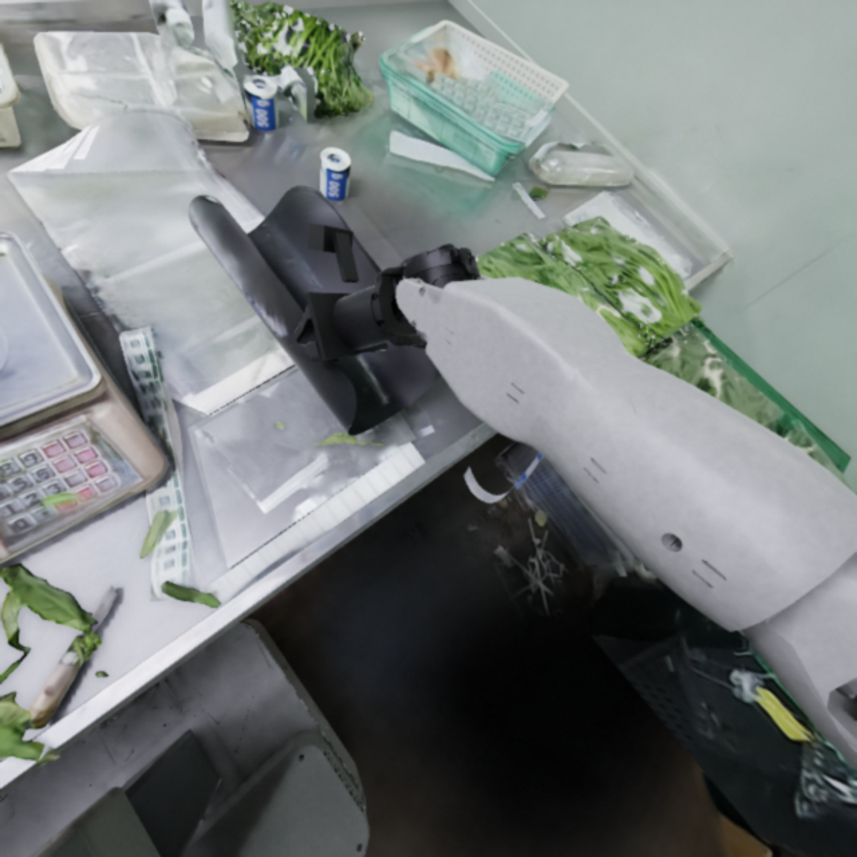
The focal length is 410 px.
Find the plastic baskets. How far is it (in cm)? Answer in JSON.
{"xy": [497, 111], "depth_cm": 84.6}
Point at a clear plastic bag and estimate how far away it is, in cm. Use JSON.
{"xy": [283, 474], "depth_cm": 57.1}
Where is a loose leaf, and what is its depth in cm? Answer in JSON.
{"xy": [42, 601], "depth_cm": 45.0}
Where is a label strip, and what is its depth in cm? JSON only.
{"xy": [164, 427], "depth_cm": 55.2}
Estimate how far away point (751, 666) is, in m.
0.84
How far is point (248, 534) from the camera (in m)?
0.53
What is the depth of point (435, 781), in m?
1.11
